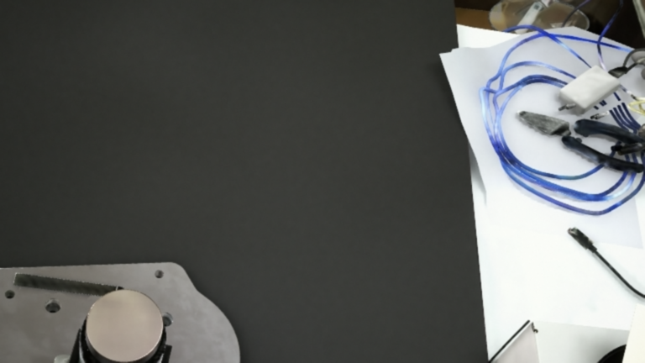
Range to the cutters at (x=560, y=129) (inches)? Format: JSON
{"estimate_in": 46.9}
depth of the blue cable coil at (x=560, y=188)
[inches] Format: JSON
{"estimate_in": 44.8}
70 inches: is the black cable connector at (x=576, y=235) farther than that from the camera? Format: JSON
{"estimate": false}
